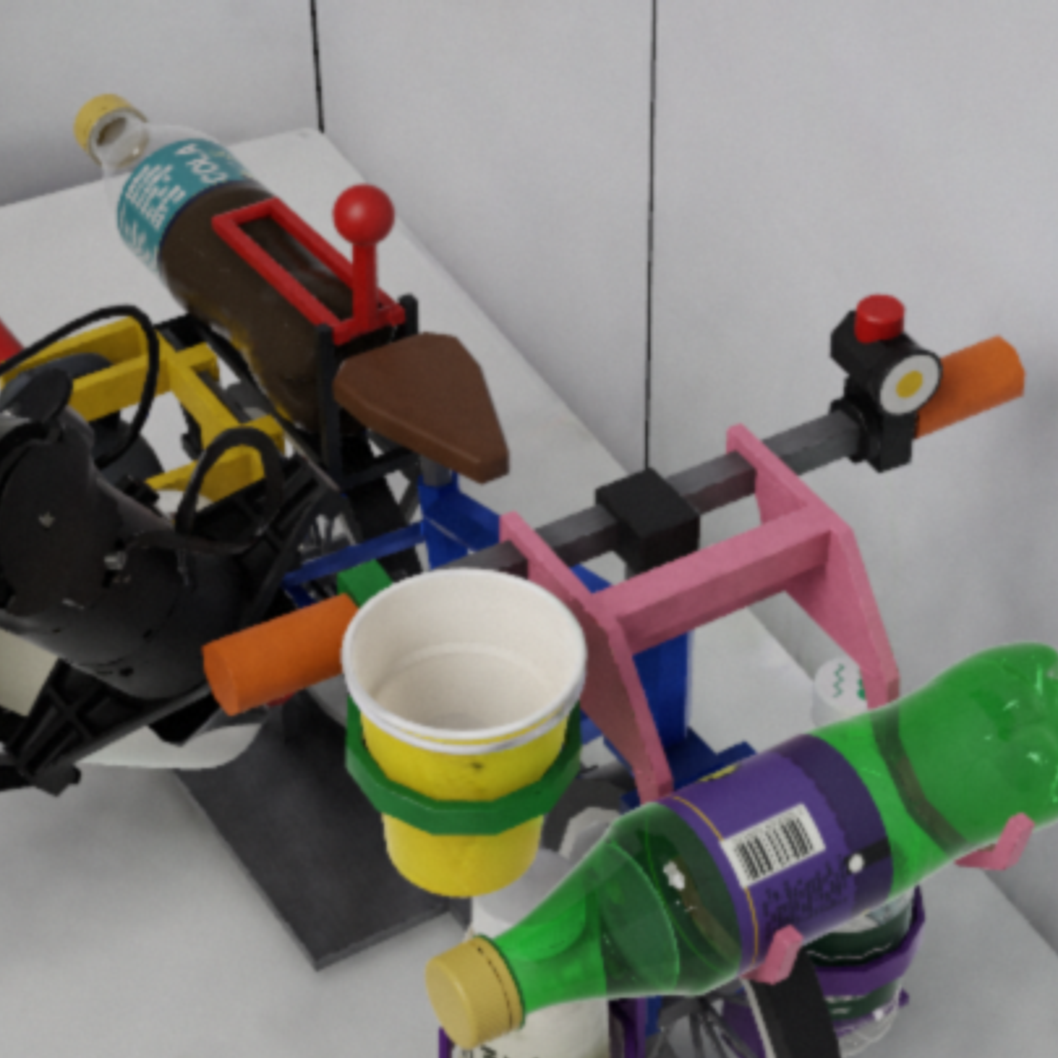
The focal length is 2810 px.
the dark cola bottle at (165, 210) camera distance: 1193 millimetres
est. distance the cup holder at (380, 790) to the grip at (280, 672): 56 millimetres
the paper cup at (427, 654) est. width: 74 millimetres
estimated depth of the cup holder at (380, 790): 858 millimetres
